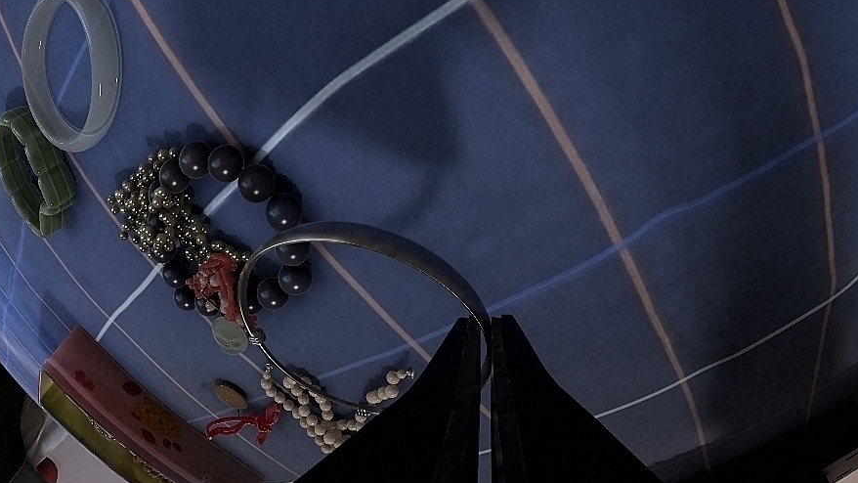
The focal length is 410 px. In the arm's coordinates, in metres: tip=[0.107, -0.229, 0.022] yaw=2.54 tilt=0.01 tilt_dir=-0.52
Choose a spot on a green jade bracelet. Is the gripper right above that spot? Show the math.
Green jade bracelet: at (63, 189)
Going straight down, the gripper lands at: (489, 238)
Offset right in the image ≈ -0.204 m
Offset up in the image ≈ 0.032 m
Image right, in the arm's axes = (cos(yaw), sin(yaw)) = (cos(2.54), sin(2.54)) = (-0.824, 0.566)
Image up, in the arm's axes = (-sin(yaw), cos(yaw)) = (-0.566, -0.824)
Move = offset right * image right + offset up * image up = -0.204 * (-0.824, 0.566) + 0.032 * (-0.566, -0.824) = (0.150, -0.142) m
Goal = tip + move = (0.107, -0.229) + (0.150, -0.142) = (0.257, -0.371) m
Distance to move = sqrt(0.150^2 + (-0.142)^2) = 0.207 m
Lined up (within 0.02 m)? 0.207 >= 0.02, so no
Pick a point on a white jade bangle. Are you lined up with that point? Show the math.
White jade bangle: at (66, 135)
Going straight down, the gripper lands at: (489, 238)
Offset right in the image ≈ -0.184 m
Offset up in the image ≈ 0.057 m
Image right, in the arm's axes = (cos(yaw), sin(yaw)) = (cos(2.54), sin(2.54)) = (-0.824, 0.566)
Image up, in the arm's axes = (-sin(yaw), cos(yaw)) = (-0.566, -0.824)
Move = offset right * image right + offset up * image up = -0.184 * (-0.824, 0.566) + 0.057 * (-0.566, -0.824) = (0.119, -0.151) m
Goal = tip + move = (0.107, -0.229) + (0.119, -0.151) = (0.226, -0.380) m
Distance to move = sqrt(0.119^2 + (-0.151)^2) = 0.192 m
Lined up (within 0.02 m)? 0.192 >= 0.02, so no
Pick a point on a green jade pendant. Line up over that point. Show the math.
Green jade pendant: at (235, 333)
Going straight down, the gripper lands at: (489, 238)
Offset right in the image ≈ -0.110 m
Offset up in the image ≈ -0.041 m
Image right, in the arm's axes = (cos(yaw), sin(yaw)) = (cos(2.54), sin(2.54)) = (-0.824, 0.566)
Image up, in the arm's axes = (-sin(yaw), cos(yaw)) = (-0.566, -0.824)
Move = offset right * image right + offset up * image up = -0.110 * (-0.824, 0.566) + (-0.041) * (-0.566, -0.824) = (0.114, -0.028) m
Goal = tip + move = (0.107, -0.229) + (0.114, -0.028) = (0.221, -0.257) m
Distance to move = sqrt(0.114^2 + (-0.028)^2) = 0.117 m
Lined up already (within 0.02 m)? 0.117 >= 0.02, so no
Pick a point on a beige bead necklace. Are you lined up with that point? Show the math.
Beige bead necklace: at (332, 437)
Going straight down, the gripper lands at: (489, 238)
Offset right in the image ≈ -0.082 m
Offset up in the image ≈ -0.116 m
Image right, in the arm's axes = (cos(yaw), sin(yaw)) = (cos(2.54), sin(2.54)) = (-0.824, 0.566)
Image up, in the arm's axes = (-sin(yaw), cos(yaw)) = (-0.566, -0.824)
Move = offset right * image right + offset up * image up = -0.082 * (-0.824, 0.566) + (-0.116) * (-0.566, -0.824) = (0.133, 0.049) m
Goal = tip + move = (0.107, -0.229) + (0.133, 0.049) = (0.240, -0.180) m
Distance to move = sqrt(0.133^2 + 0.049^2) = 0.142 m
Lined up (within 0.02 m)? 0.142 >= 0.02, so no
